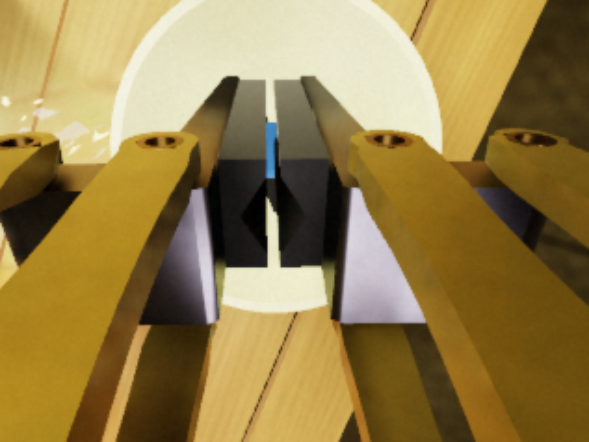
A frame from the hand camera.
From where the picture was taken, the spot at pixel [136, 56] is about 122 mm away.
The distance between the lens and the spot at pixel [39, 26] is 176 mm.
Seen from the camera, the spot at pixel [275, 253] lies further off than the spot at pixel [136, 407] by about 124 mm.
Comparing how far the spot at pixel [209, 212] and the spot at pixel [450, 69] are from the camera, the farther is the spot at pixel [450, 69].
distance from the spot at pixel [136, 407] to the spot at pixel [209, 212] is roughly 26 mm
